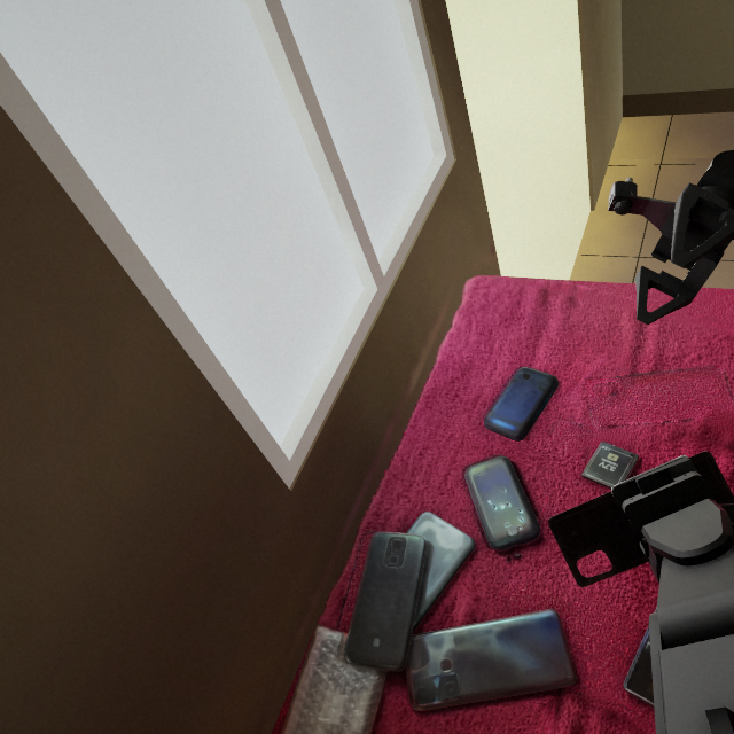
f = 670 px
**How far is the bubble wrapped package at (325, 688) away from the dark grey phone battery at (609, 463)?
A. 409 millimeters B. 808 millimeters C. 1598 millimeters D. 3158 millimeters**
A

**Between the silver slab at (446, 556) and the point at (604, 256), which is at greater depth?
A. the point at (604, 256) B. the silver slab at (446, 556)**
A

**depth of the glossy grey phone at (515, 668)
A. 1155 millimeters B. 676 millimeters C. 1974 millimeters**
B

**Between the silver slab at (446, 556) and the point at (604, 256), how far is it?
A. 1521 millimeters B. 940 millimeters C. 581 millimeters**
A

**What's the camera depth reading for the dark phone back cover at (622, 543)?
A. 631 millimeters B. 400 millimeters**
A

